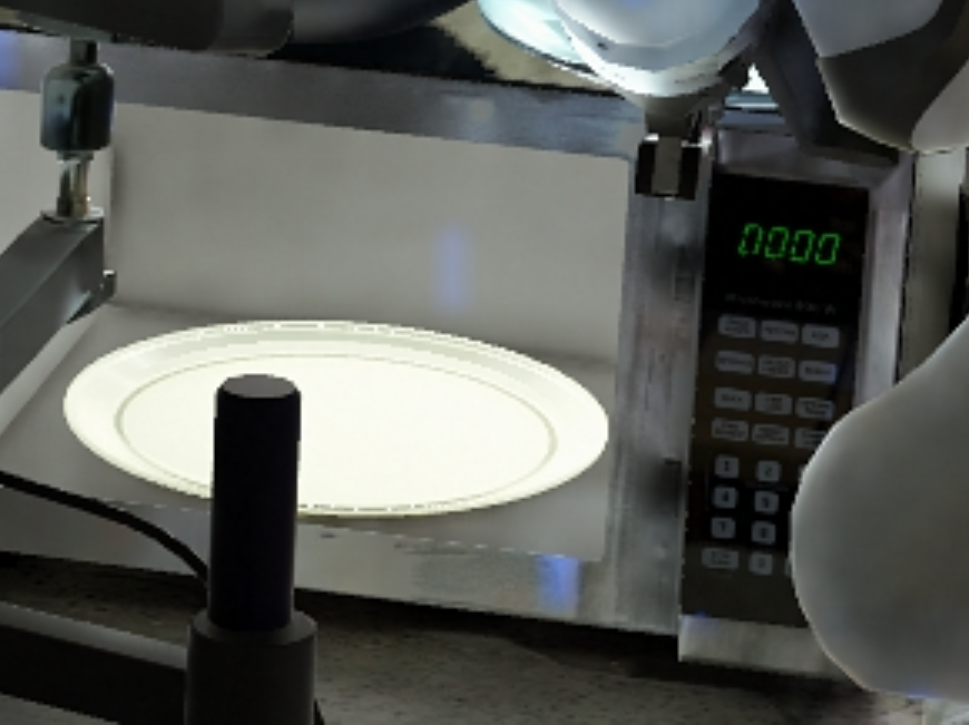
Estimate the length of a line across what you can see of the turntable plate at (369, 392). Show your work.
True size ≈ 26.7 cm
Edge pixels: (66, 417), (607, 417)
Apparent size = 607 − 66 = 541 px
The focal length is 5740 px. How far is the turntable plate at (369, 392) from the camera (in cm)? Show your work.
Depth = focal length × true size ÷ apparent size = 5740 × 26.7 ÷ 541 = 283.3 cm
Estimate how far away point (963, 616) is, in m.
1.87
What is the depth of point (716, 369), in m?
2.59
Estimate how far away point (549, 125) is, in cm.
261.2
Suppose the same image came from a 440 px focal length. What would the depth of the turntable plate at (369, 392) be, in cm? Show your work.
Depth = focal length × true size ÷ apparent size = 440 × 26.7 ÷ 541 = 21.7 cm
